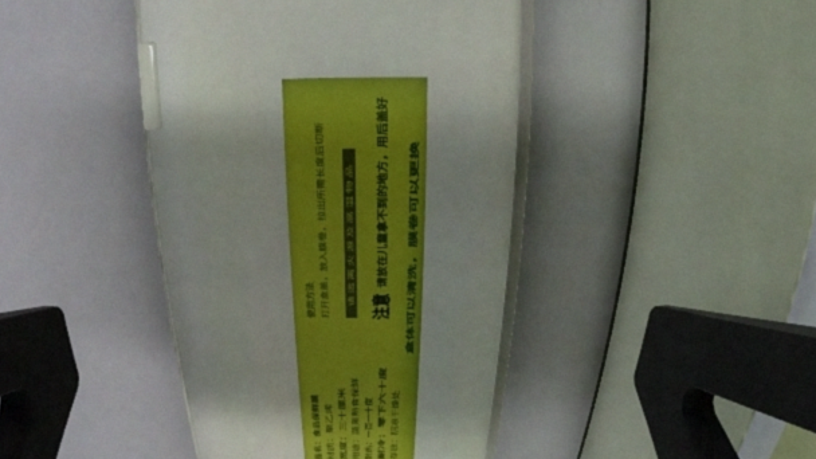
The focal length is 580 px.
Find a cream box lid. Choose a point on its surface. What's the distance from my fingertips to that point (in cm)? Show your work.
Where the fingertips would meet: at (357, 354), depth ≈ 8.2 cm
Cream box lid: at (321, 454), depth ≈ 14.0 cm
Forward = object depth − fingertip depth = 14.0 − 8.2 = 5.8 cm
Right of the fingertips ≈ -0.9 cm
Down from the fingertips ≈ 4.1 cm
Straight-line distance = √(forward² + right² + down²) = √(5.8² + (-0.9)² + 4.1²) = 7.2 cm
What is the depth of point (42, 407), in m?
0.071
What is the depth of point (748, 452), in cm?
12.6
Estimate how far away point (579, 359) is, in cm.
16.3
